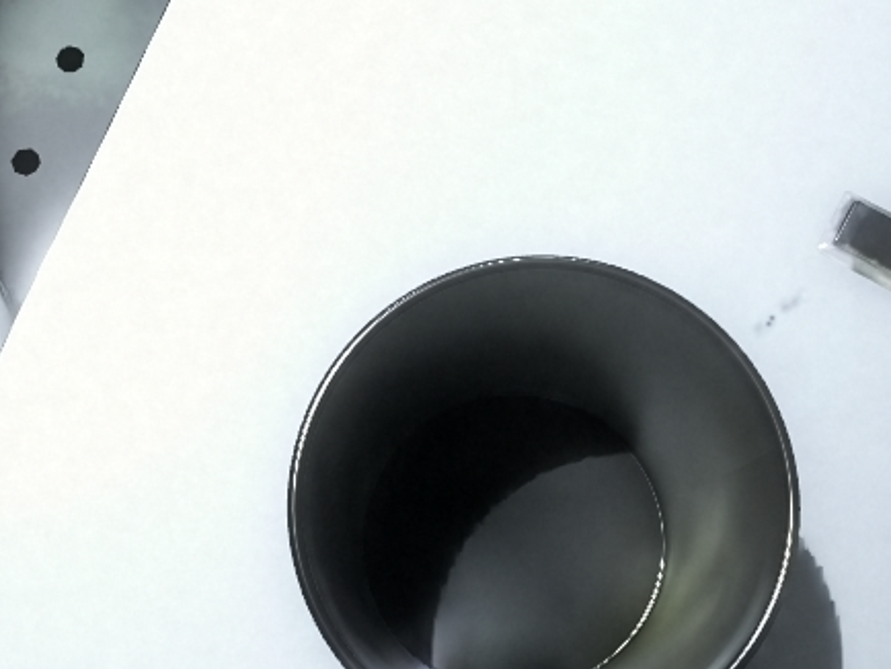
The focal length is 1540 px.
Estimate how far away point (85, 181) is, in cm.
28.7
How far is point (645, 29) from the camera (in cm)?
29.9
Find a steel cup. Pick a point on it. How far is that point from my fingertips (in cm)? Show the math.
Where the fingertips would meet: pixel (593, 641), depth ≈ 12.0 cm
Steel cup: pixel (577, 606), depth ≈ 27.4 cm
Forward = object depth − fingertip depth = 27.4 − 12.0 = 15.4 cm
Right of the fingertips ≈ 0.7 cm
Down from the fingertips ≈ 1.8 cm
Distance = √(forward² + right² + down²) = √(15.4² + 0.7² + 1.8²) = 15.5 cm
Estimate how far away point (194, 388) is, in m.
0.281
